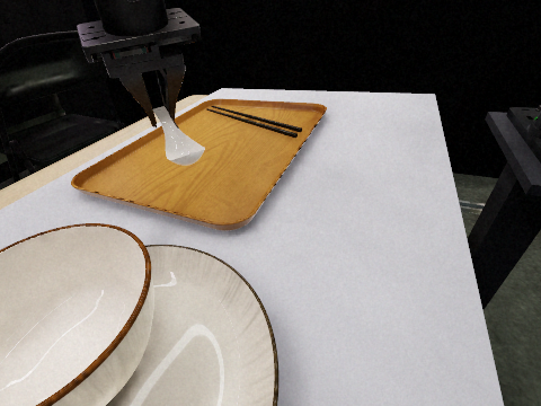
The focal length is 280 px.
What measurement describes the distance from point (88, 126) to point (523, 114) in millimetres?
1366

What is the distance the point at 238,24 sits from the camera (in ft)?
4.428

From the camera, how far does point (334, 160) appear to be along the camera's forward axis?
386 millimetres

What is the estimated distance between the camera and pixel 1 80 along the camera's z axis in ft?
2.451

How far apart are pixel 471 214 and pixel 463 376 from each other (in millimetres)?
1307

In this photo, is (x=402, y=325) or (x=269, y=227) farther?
(x=269, y=227)

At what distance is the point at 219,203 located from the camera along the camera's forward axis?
12.13 inches

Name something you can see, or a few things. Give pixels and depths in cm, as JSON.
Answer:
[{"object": "white spoon", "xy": [178, 147], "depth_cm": 27.0}]

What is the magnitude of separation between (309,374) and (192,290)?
0.098 metres

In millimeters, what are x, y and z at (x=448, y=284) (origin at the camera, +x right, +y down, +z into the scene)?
(130, 61, 223)

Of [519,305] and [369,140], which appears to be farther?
[519,305]

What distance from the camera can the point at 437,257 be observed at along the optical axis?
24.5cm

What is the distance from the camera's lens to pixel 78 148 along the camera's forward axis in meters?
0.997

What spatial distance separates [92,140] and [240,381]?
3.868 feet

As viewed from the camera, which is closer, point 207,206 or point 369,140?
point 207,206

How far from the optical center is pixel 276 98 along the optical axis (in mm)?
633

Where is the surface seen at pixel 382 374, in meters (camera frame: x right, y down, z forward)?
(0.064, 0.100, 0.172)

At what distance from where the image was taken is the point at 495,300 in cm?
93.3
